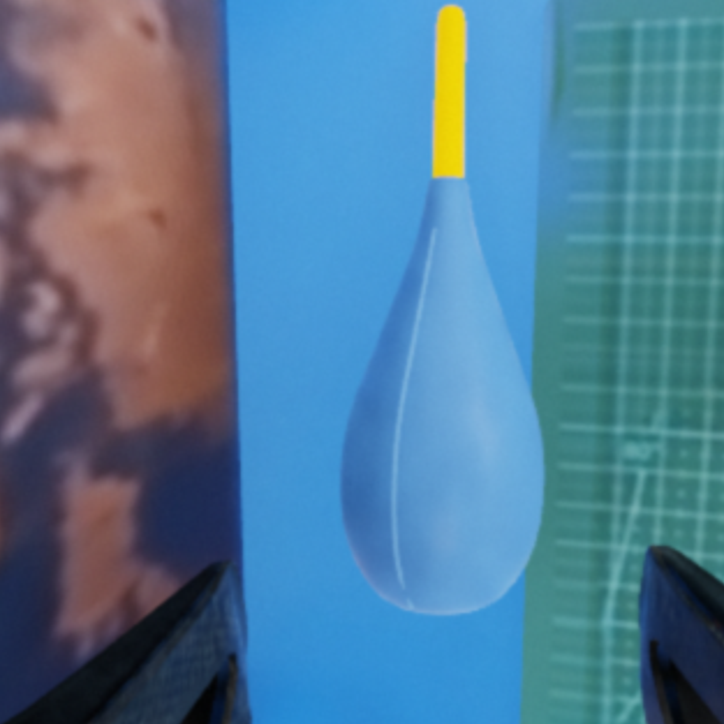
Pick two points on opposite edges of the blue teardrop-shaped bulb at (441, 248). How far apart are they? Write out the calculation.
Actual span ≈ 13.7 cm
Edge pixels: (441, 6), (441, 615)
Apparent span = 615 - 6 = 609 px
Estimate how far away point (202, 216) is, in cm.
15.8
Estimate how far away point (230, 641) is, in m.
0.085
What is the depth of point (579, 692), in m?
0.172
